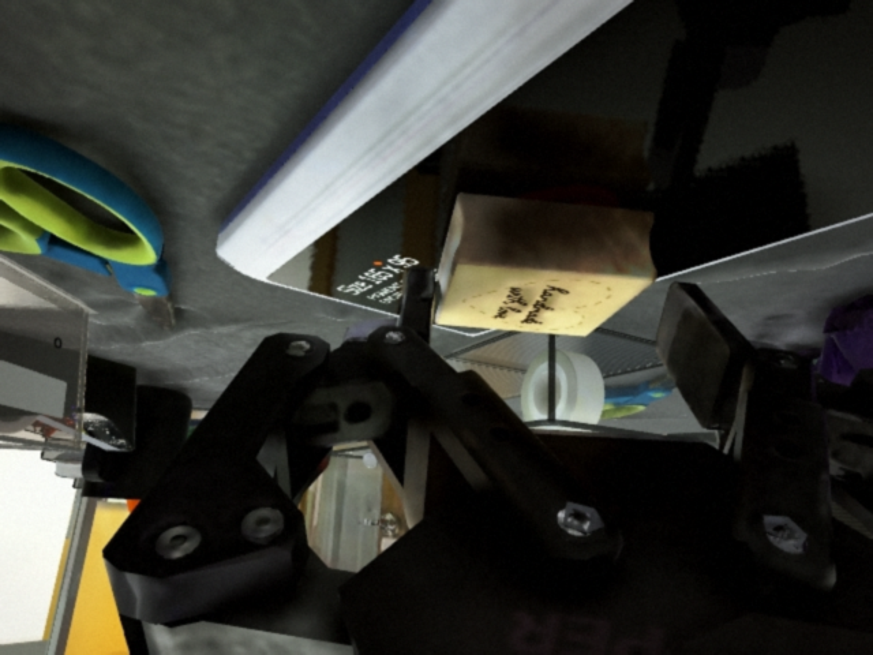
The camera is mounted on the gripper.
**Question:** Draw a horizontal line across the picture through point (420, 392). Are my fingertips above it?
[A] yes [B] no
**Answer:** A

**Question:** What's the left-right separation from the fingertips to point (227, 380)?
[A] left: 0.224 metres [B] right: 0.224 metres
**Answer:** A

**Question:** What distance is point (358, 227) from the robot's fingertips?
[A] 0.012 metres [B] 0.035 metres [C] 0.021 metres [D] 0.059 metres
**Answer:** D

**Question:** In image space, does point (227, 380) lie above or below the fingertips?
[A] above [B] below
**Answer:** B

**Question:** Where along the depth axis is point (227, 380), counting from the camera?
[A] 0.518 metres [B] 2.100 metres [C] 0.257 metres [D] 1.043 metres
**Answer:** A

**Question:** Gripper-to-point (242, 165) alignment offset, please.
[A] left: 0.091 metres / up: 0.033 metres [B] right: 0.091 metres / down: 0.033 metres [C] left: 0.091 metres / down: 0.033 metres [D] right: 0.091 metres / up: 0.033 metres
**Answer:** A

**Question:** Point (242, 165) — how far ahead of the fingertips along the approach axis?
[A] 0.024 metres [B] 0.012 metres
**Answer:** A

